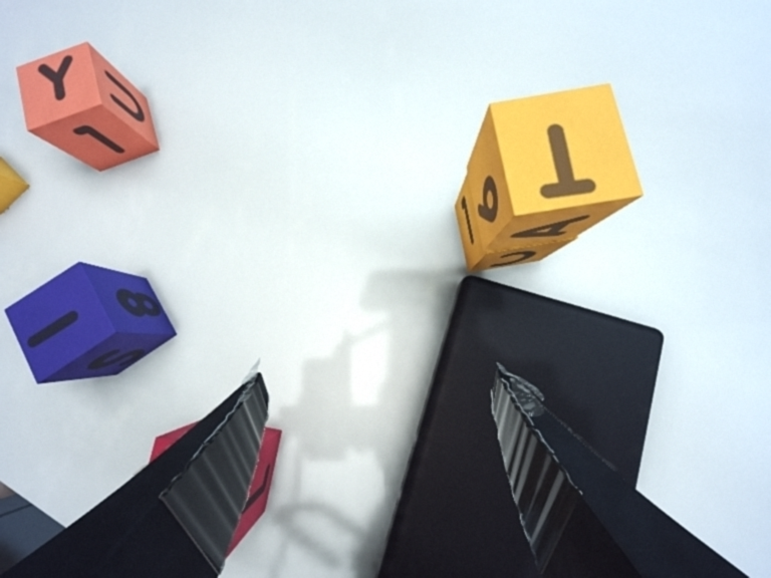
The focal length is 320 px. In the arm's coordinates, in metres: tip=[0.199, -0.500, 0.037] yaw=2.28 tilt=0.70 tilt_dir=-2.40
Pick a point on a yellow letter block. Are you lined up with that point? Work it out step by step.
Yellow letter block: at (581, 166)
Where the gripper would land if it went straight down: (391, 363)
Gap right in the image ≈ 0.080 m
Gap up in the image ≈ 0.080 m
Image right, in the arm's axes = (cos(yaw), sin(yaw)) = (cos(2.28), sin(2.28)) = (-0.651, 0.759)
Image up, in the arm's axes = (-sin(yaw), cos(yaw)) = (-0.759, -0.651)
Move = gap right × image right + gap up × image up = 0.080 × (-0.651, 0.759) + 0.080 × (-0.759, -0.651) = (-0.113, 0.009) m
Goal = tip + move = (0.199, -0.500) + (-0.113, 0.009) = (0.086, -0.491) m
Length of the move = √((-0.113)² + 0.009²) = 0.113 m
Lined up (within 0.02 m)? 0.113 ≥ 0.02, so no
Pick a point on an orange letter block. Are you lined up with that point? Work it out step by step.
Orange letter block: at (68, 96)
Where the gripper would land if it went straight down: (391, 363)
Gap right in the image ≈ -0.195 m
Gap up in the image ≈ 0.172 m
Image right, in the arm's axes = (cos(yaw), sin(yaw)) = (cos(2.28), sin(2.28)) = (-0.651, 0.759)
Image up, in the arm's axes = (-sin(yaw), cos(yaw)) = (-0.759, -0.651)
Move = gap right × image right + gap up × image up = -0.195 × (-0.651, 0.759) + 0.172 × (-0.759, -0.651) = (-0.004, -0.260) m
Goal = tip + move = (0.199, -0.500) + (-0.004, -0.260) = (0.195, -0.760) m
Length of the move = √((-0.004)² + (-0.260)²) = 0.260 m
Lined up (within 0.02 m)? 0.260 ≥ 0.02, so no
